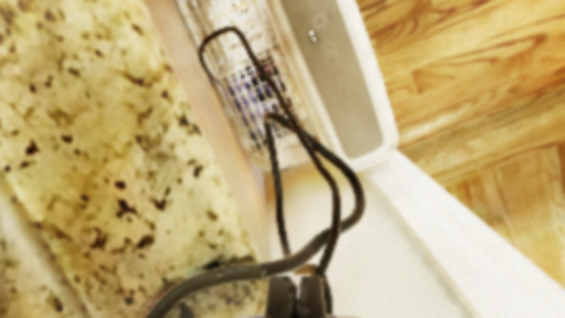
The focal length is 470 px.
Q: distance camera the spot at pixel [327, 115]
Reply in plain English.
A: The depth of the spot at pixel [327, 115] is 67.7 cm.
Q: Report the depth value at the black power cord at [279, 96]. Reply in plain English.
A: Measured from the camera, the black power cord at [279, 96] is 47.7 cm away.
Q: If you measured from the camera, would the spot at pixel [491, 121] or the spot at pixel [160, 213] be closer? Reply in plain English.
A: Of the spot at pixel [160, 213] and the spot at pixel [491, 121], the one nearer the lens is the spot at pixel [160, 213].
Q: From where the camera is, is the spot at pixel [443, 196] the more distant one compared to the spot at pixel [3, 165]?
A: Yes
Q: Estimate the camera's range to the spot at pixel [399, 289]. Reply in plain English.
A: The distance from the camera to the spot at pixel [399, 289] is 43.7 cm.
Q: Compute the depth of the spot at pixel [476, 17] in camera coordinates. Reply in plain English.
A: The scene depth at the spot at pixel [476, 17] is 112.3 cm.
